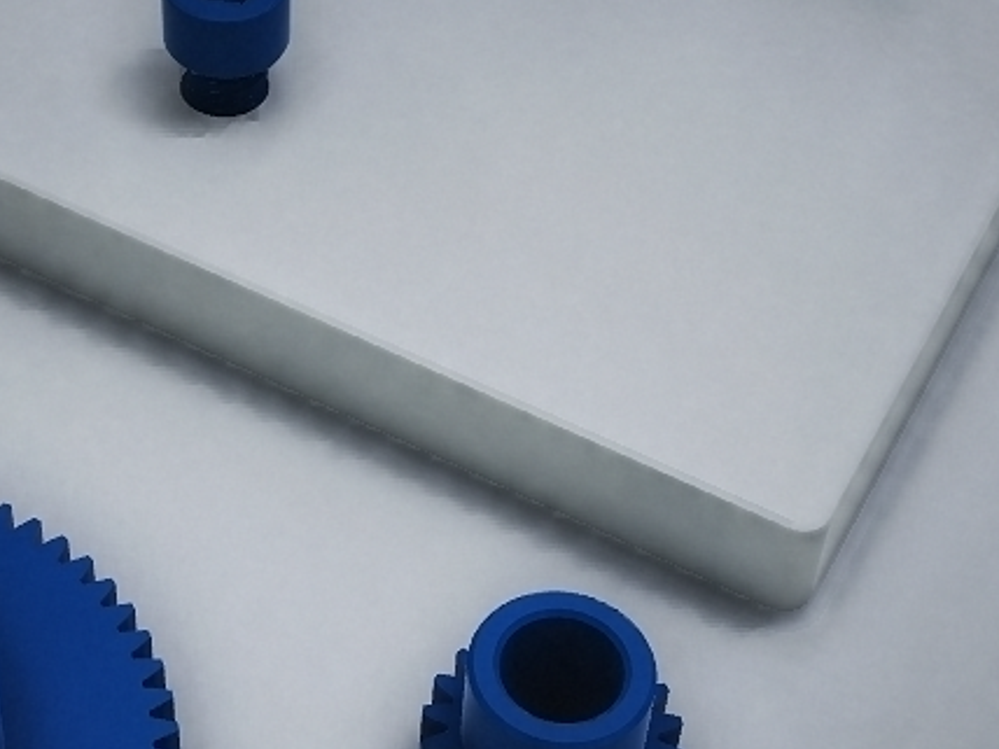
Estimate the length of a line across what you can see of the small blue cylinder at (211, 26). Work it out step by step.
Real size ≈ 1.3 cm
Endpoints: (163, 26), (291, 26)
Apparent size = 291 − 163 = 128 px
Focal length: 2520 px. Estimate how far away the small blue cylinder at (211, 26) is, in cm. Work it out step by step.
Distance = focal length × real size ÷ apparent size = 2520 × 1.3 ÷ 128 = 25.6 cm
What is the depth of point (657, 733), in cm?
21.3
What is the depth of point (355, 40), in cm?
26.6
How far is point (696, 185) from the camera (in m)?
0.253
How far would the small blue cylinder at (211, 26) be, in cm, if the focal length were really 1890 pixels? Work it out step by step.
Distance = focal length × real size ÷ apparent size = 1890 × 1.3 ÷ 128 = 19.2 cm
